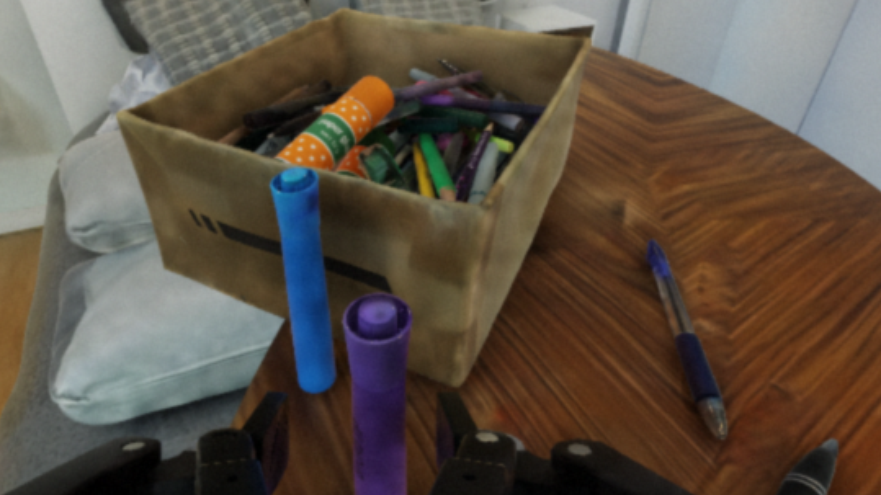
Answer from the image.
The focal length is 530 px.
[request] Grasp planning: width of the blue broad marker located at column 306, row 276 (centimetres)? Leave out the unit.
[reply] 1.7
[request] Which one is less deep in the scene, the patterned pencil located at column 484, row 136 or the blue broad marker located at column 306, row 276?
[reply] blue broad marker
